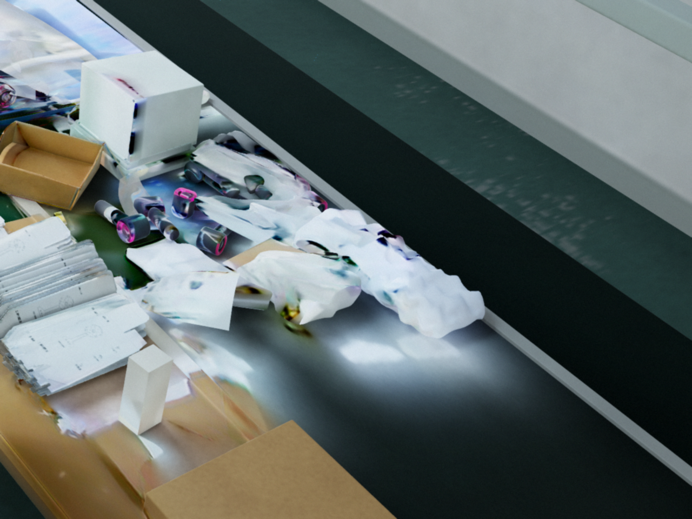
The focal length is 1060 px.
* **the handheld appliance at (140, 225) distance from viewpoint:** 2.45 m
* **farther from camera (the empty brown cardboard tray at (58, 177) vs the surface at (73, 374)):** the empty brown cardboard tray at (58, 177)
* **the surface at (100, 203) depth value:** 2.52 m
